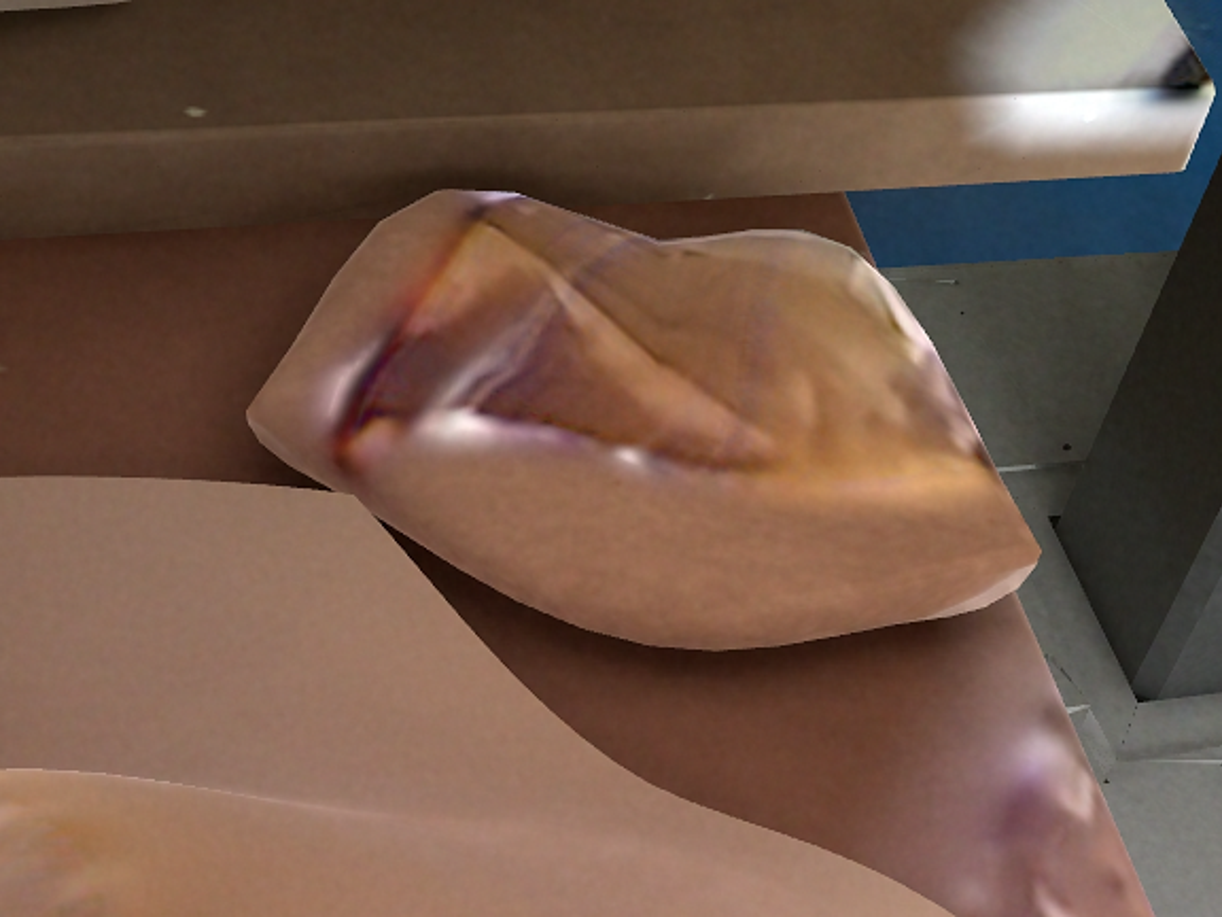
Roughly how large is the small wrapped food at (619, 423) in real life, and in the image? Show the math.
True span ≈ 16.9 cm
Edge pixels: (269, 379), (999, 472)
Span in the image = √((999 − 269)² + (472 − 379)²) = 736 px
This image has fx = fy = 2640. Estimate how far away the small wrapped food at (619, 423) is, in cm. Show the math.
Distance = focal length × true span / span in the image = 2640 × 16.9 / 736 = 60.6 cm
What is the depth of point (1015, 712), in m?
0.606
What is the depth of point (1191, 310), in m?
1.216
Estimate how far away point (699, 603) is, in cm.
57.8
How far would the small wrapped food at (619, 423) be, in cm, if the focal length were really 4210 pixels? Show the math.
Distance = focal length × true span / span in the image = 4210 × 16.9 / 736 = 96.7 cm
